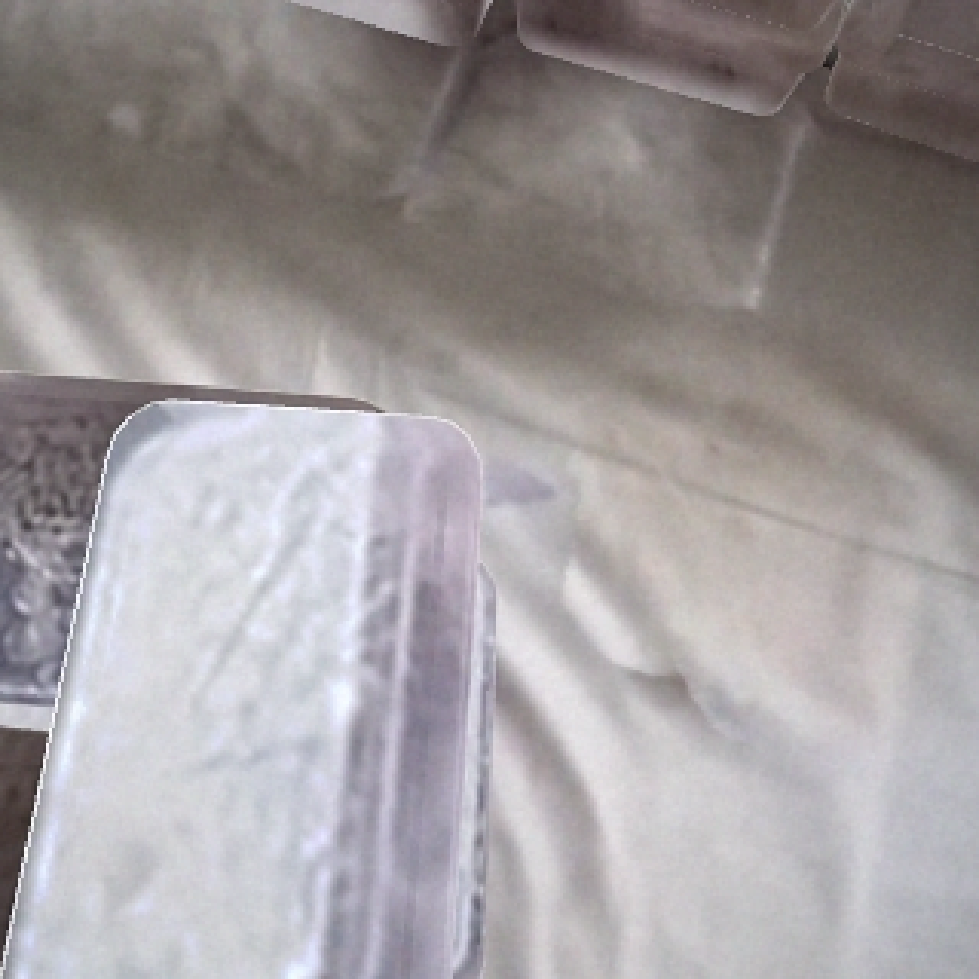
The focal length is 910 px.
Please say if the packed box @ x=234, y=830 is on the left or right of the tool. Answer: left
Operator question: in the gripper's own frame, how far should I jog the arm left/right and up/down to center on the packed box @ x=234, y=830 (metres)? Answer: left: 0.034; down: 0.050
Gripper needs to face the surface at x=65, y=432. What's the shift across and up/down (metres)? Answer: left: 0.098; up: 0.021
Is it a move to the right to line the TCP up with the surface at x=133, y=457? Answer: No.
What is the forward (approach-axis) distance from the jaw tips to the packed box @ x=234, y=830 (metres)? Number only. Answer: 0.102
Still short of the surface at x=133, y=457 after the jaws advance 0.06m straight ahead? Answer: Yes.
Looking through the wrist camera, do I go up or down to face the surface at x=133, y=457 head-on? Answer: up
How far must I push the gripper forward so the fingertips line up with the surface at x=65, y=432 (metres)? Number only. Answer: 0.188
